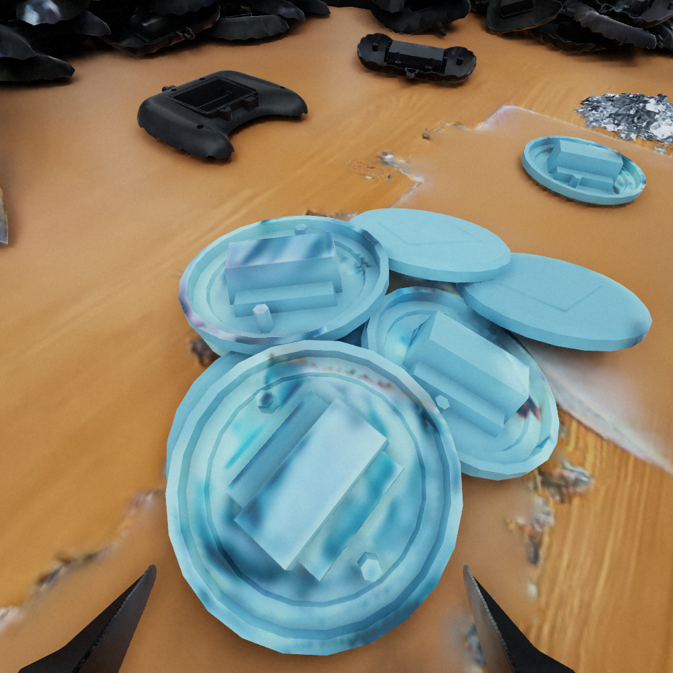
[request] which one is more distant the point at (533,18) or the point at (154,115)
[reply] the point at (533,18)
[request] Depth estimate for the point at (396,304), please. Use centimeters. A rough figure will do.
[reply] 19 cm
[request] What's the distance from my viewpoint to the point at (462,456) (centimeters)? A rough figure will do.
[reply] 14 cm
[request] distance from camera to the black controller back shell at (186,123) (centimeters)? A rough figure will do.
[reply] 29 cm
